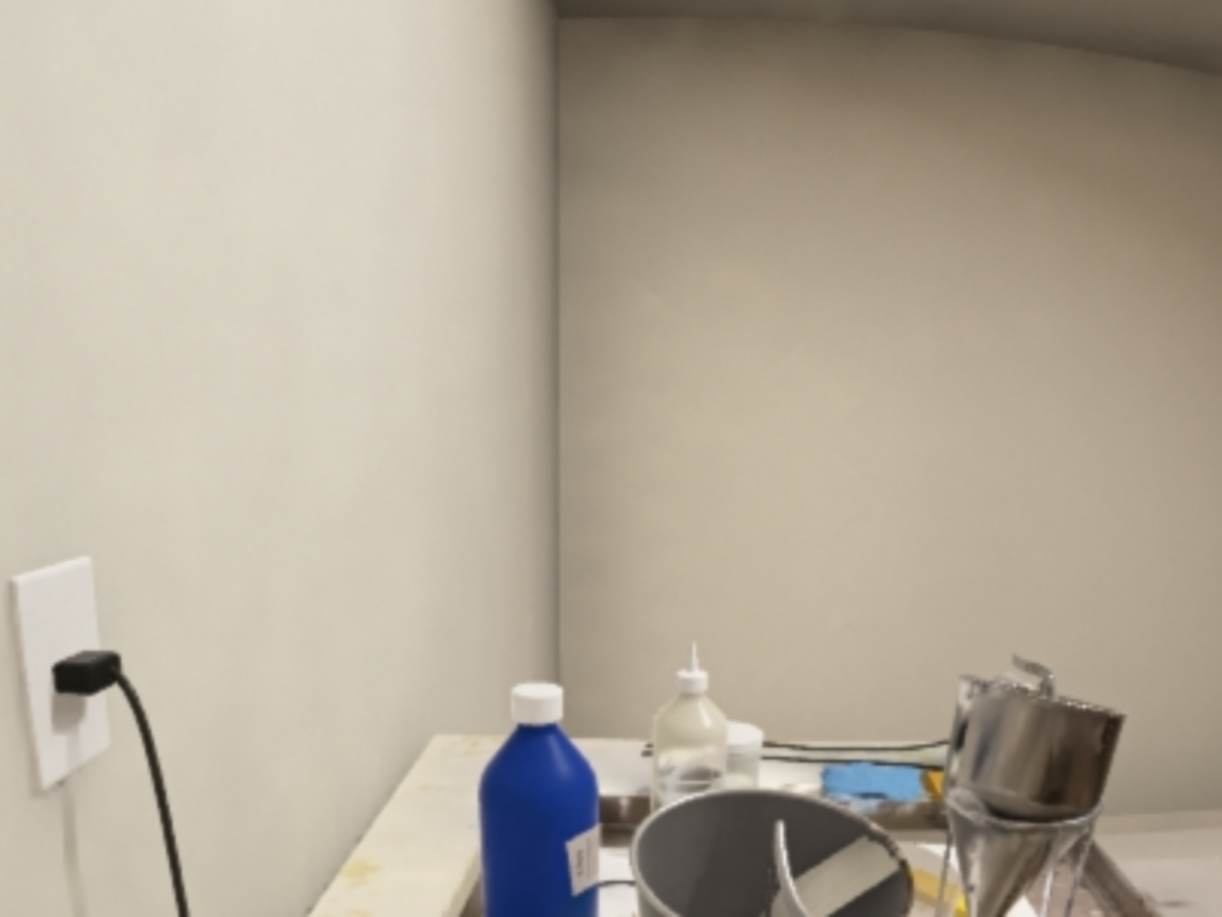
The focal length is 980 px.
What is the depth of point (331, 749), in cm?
95.9
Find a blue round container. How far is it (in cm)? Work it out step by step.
Location: (530, 879)
Opposite edges: (477, 827), (598, 827)
Size in the image = 598 - 477 = 121 px
Actual size ≈ 9.0 cm
Depth = focal length × actual size / size in the image = 980 × 9.0 / 121 = 72.9 cm
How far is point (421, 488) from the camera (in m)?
1.32
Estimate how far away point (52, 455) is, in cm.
47.9
